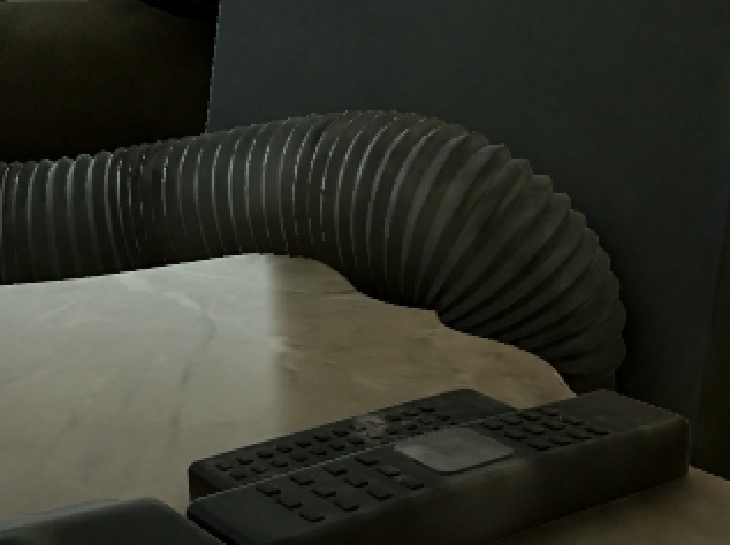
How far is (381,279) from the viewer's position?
842mm

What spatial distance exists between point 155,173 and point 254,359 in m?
0.296

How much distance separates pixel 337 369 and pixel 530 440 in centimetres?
18.5

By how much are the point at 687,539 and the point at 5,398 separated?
1.030 ft

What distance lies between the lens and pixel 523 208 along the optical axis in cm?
81.6

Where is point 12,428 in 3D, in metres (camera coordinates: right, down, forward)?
(-0.146, 0.065, 0.558)

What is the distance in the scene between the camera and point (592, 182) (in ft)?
2.905

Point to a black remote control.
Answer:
(325,539)

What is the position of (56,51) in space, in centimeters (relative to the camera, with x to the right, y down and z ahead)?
(-27.6, -19.8, 121.9)

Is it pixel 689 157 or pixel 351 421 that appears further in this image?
pixel 689 157

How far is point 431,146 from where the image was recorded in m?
0.831

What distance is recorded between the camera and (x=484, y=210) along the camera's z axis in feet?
2.653

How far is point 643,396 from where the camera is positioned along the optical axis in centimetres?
86.2

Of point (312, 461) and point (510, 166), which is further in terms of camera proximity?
point (510, 166)

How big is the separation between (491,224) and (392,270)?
0.231 ft

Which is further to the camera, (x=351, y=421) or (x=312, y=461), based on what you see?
(x=351, y=421)

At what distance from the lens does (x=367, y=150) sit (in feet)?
2.758

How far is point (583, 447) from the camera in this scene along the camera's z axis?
1.484ft
